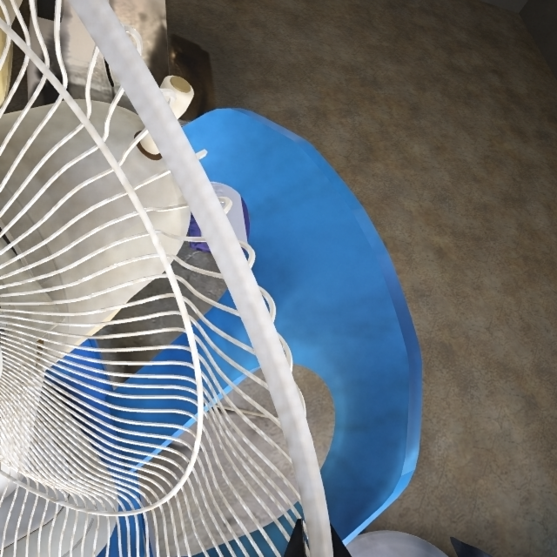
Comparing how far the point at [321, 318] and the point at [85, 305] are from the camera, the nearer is the point at [85, 305].
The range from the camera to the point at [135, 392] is 594 mm.
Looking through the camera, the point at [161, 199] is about 275 mm away.
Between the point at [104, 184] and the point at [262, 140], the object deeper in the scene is the point at [262, 140].
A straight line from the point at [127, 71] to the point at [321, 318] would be 345 mm long.
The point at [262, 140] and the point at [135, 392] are 313 mm apart.
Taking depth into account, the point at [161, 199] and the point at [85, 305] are 68 mm apart.
